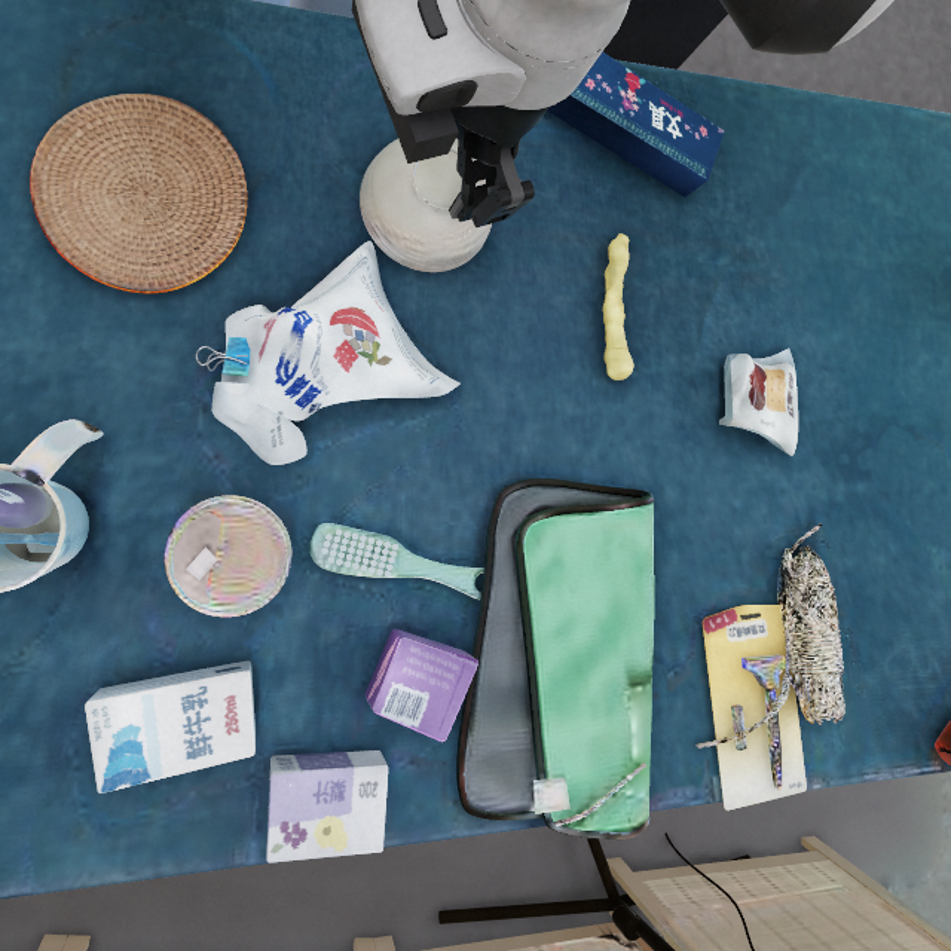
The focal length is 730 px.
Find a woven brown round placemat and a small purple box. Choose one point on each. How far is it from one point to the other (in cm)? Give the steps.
Woven brown round placemat: at (113, 162), depth ≈ 56.5 cm
Small purple box: at (404, 675), depth ≈ 56.3 cm
Difference in the image plane ≈ 45.3 cm
Depth difference = 56.5 - 56.3 = 0.2 cm
Straight-line distance = sqrt(difference in the image plane^2 + depth difference^2) = sqrt(45.3^2 + 0.2^2) = 45.3 cm
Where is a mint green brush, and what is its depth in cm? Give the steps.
Position in the image: (375, 556)
Opposite edges: (310, 543), (476, 576)
Span in the image = sqrt((476 - 310)^2 + (576 - 543)^2) = 169 px
Real span ≈ 14.1 cm
Depth = focal length * real span / span in the image = 730 * 14.1 / 169 = 60.9 cm
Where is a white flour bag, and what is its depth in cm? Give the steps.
Position in the image: (330, 335)
Opposite edges: (217, 419), (398, 322)
Span in the image = sqrt((398 - 217)^2 + (419 - 322)^2) = 205 px
Real span ≈ 16.0 cm
Depth = focal length * real span / span in the image = 730 * 16.0 / 205 = 57.0 cm
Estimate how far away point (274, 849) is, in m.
0.54
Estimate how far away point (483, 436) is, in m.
0.64
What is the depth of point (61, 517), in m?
0.46
